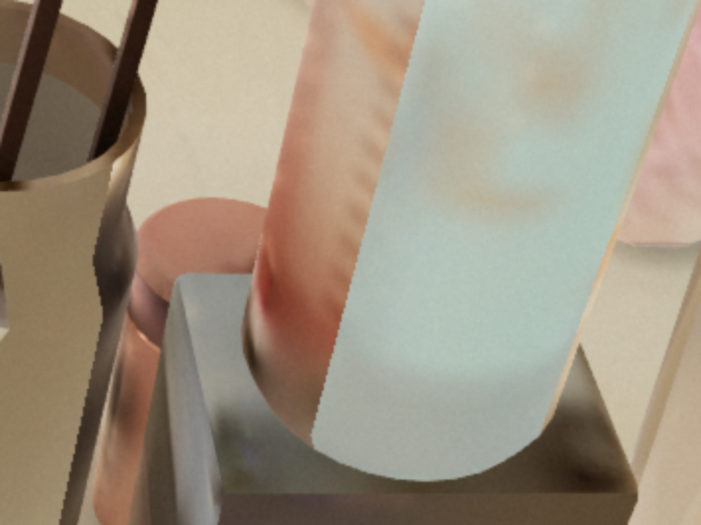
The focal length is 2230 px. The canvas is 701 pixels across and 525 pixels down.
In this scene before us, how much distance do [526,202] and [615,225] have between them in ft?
0.088

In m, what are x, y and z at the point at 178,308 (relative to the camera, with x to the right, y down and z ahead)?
(-0.034, 0.009, 0.443)

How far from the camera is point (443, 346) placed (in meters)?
0.390

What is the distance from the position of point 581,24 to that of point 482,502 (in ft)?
0.354

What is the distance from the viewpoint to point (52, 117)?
1.320 ft

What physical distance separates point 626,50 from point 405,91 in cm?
3.5

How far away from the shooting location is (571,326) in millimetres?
402

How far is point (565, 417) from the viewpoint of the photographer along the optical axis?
0.437m

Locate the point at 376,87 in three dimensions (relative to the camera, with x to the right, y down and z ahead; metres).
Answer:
(0.004, -0.028, 0.364)

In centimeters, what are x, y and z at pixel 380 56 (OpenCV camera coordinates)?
(0.5, -3.3, 36.0)

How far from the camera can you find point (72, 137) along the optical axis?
40.2 centimetres

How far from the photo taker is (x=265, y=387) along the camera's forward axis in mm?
415

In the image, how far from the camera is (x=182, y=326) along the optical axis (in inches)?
17.27

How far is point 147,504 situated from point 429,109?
0.145 m

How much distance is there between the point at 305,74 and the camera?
383 millimetres

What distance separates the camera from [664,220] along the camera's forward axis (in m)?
0.673

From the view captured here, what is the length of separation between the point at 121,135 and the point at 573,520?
0.377 ft

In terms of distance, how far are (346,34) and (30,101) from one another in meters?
0.056
